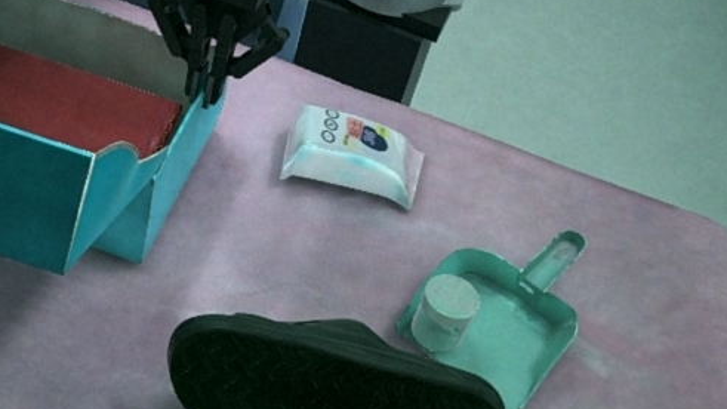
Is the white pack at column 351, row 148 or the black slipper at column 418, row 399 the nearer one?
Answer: the black slipper
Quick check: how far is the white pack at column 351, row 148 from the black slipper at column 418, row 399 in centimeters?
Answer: 29.9 cm
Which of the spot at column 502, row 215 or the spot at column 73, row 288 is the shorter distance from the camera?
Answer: the spot at column 73, row 288
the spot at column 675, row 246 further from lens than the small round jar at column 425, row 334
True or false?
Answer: true
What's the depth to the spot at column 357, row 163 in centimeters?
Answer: 112.5 cm
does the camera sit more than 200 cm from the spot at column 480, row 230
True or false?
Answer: false
